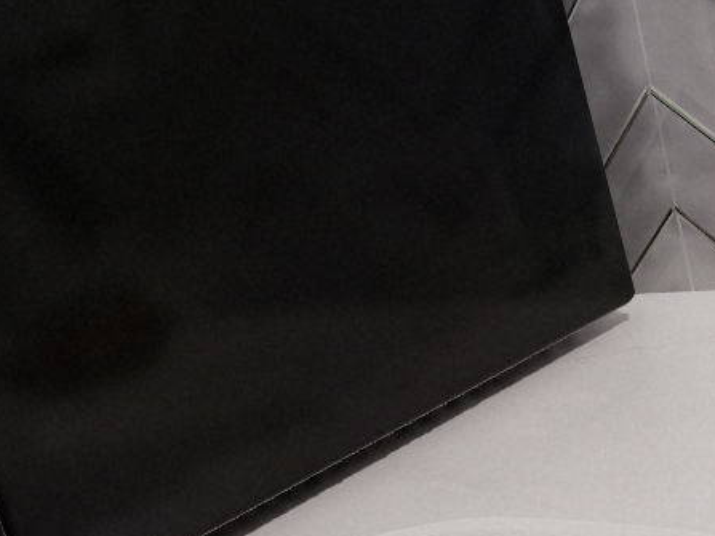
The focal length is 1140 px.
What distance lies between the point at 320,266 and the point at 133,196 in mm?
84

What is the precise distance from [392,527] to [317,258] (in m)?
0.105

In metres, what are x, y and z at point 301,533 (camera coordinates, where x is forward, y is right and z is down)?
(0.393, -0.019, 0.092)

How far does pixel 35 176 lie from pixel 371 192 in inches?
5.65

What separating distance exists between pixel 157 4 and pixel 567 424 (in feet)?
0.709

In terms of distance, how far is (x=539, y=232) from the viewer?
521 millimetres

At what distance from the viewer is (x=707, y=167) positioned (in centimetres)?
57.8

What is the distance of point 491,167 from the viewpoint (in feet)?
1.642

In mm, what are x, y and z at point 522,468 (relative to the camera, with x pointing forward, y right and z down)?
(404, 58, 71)

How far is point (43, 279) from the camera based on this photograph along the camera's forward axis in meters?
0.349

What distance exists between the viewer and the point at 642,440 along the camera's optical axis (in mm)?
401

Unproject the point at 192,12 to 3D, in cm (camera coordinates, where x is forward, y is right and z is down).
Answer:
(39.4, -5.7, -8.8)

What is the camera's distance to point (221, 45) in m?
0.402

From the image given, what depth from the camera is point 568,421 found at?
0.442 m

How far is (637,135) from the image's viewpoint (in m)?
0.603

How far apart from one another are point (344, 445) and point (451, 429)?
2.27 inches

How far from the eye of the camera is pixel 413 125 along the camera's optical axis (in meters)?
0.467
